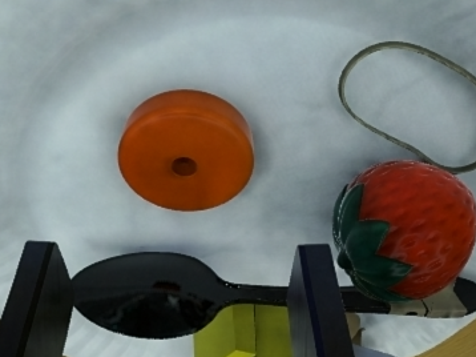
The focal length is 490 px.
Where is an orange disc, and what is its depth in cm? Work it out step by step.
Pixel: (161, 163)
Edge pixels: (118, 150), (253, 150)
Span in pixels = 253 - 118 = 135 px
Physical span ≈ 3.5 cm
Distance from the camera = focal length · physical span / span in pixels = 490 · 3.5 / 135 = 12.7 cm
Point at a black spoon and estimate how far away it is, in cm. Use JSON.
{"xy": [198, 293], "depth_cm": 14.8}
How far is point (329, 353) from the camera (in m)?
0.075
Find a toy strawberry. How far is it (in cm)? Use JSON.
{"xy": [427, 228], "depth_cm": 11.2}
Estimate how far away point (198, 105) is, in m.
0.120
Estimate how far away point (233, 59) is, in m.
0.123
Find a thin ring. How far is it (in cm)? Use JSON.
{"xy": [370, 48], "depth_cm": 11.8}
